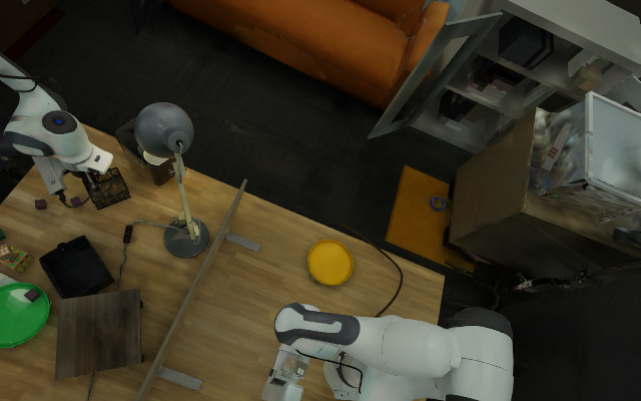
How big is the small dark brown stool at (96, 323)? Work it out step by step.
Real span ≈ 20.2 cm
Edge pixels: (92, 294), (103, 370)
Apparent span = √((103 - 92)² + (370 - 294)²) = 77 px
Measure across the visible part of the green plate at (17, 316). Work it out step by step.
Real span ≈ 16.6 cm
Edge pixels: (24, 282), (24, 341)
Apparent span = 341 - 282 = 59 px
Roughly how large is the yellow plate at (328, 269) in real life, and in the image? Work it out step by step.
Real span ≈ 17.3 cm
Edge pixels: (330, 239), (330, 285)
Apparent span = 285 - 239 = 46 px
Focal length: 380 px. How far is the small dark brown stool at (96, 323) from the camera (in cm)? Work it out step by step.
Depth = focal length · real span / apparent span = 380 · 20.2 / 77 = 99.7 cm
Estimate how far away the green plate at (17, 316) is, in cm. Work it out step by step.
Depth = focal length · real span / apparent span = 380 · 16.6 / 59 = 106.9 cm
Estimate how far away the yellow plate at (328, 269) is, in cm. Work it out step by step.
Depth = focal length · real span / apparent span = 380 · 17.3 / 46 = 142.9 cm
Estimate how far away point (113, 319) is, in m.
1.031
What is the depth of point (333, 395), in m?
1.237
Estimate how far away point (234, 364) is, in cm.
119.7
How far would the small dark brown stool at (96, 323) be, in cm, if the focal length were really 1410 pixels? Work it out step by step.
Depth = focal length · real span / apparent span = 1410 · 20.2 / 77 = 369.9 cm
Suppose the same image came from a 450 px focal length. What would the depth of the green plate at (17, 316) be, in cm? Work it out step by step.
Depth = focal length · real span / apparent span = 450 · 16.6 / 59 = 126.6 cm
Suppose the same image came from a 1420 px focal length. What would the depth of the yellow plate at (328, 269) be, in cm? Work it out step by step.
Depth = focal length · real span / apparent span = 1420 · 17.3 / 46 = 534.0 cm
